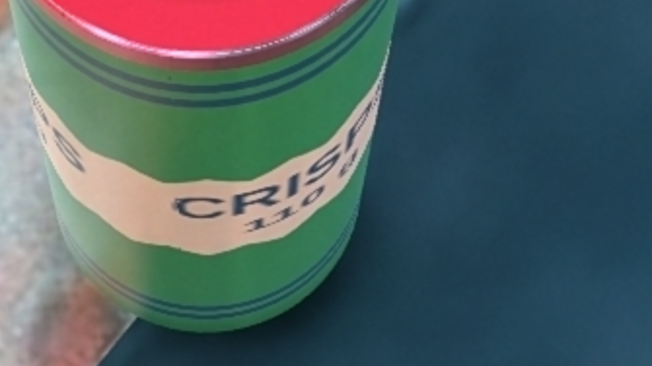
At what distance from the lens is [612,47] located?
0.65 m

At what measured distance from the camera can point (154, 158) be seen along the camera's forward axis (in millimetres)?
494

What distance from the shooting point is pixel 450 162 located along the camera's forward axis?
2.106 ft

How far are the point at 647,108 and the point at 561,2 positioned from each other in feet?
0.10

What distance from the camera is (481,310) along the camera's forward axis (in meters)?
0.63

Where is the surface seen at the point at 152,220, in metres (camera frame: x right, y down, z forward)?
(-0.031, 0.007, 0.539)

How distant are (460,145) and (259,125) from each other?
172mm

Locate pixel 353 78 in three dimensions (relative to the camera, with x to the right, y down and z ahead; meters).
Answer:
(0.004, -0.017, 0.484)

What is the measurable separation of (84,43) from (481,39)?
0.707ft

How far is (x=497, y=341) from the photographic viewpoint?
633mm

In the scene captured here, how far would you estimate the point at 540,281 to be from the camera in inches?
25.04

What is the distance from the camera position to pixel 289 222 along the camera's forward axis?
55.2 centimetres

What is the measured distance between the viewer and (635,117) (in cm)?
64.5

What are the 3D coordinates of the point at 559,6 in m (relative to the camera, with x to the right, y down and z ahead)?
(0.050, -0.038, 0.650)

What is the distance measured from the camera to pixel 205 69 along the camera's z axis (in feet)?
1.44
